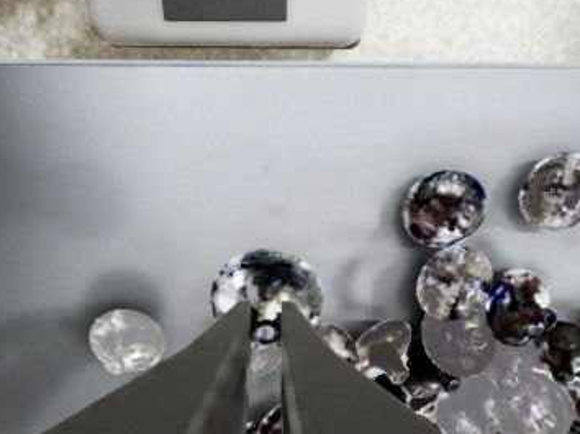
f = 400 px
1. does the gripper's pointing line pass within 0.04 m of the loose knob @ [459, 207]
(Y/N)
N.
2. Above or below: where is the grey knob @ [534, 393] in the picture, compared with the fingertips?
Below.
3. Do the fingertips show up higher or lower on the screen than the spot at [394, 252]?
Lower.
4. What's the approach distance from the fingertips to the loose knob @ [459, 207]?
0.044 m.
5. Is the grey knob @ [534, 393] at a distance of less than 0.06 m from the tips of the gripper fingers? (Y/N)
N.
